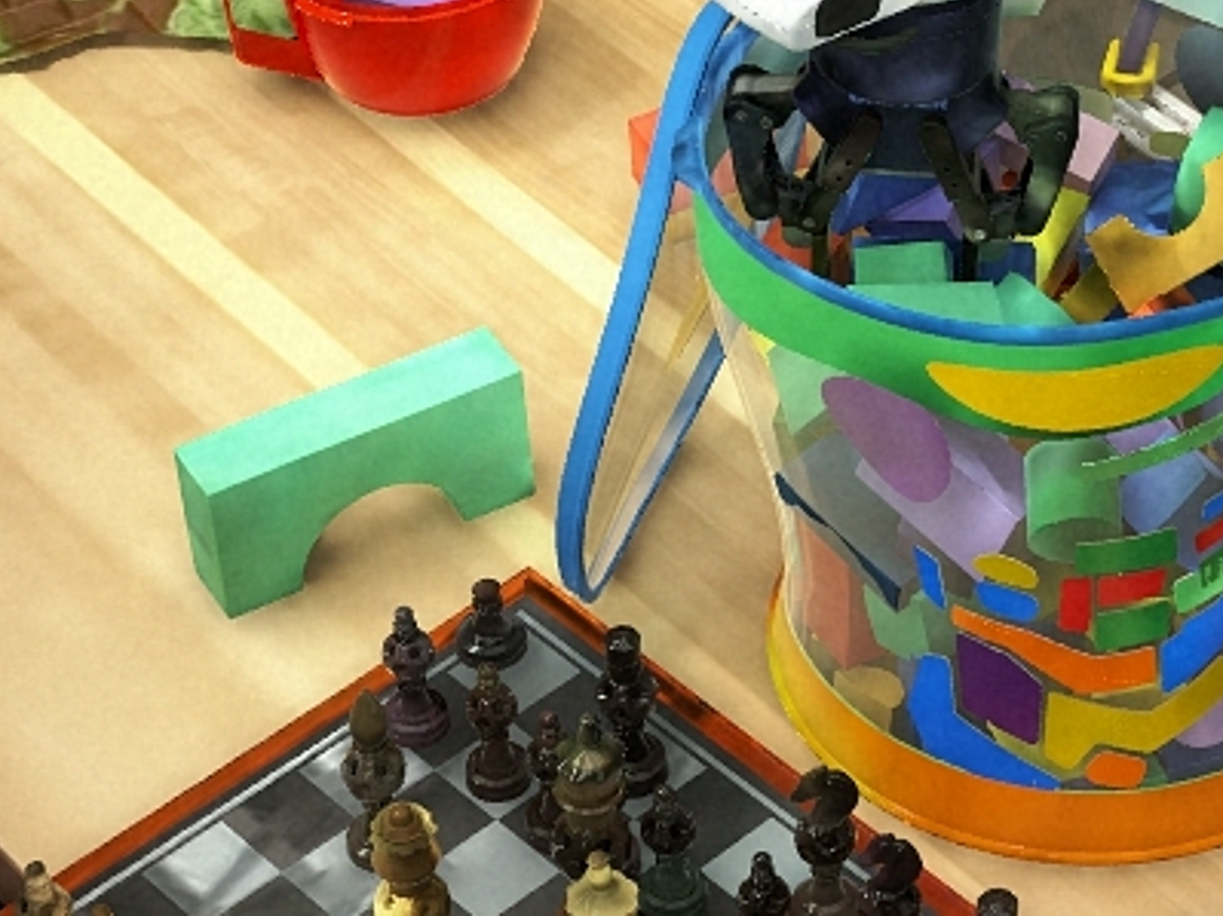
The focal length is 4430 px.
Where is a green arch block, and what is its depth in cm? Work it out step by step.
Pixel: (412, 427)
Endpoints: (190, 538), (523, 401)
Span in the image = sqrt((523 - 190)**2 + (538 - 401)**2) = 360 px
True span ~ 15.6 cm
Distance from the camera = focal length * true span / span in the image = 4430 * 15.6 / 360 = 192.0 cm
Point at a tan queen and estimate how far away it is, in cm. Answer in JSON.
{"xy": [396, 840], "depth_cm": 166.8}
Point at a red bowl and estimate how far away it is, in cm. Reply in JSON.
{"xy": [485, 35], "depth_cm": 216.3}
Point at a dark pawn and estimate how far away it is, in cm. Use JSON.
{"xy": [406, 712], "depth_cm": 183.6}
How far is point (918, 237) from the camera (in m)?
1.851
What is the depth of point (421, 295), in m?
2.095
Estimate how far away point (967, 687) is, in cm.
178.0
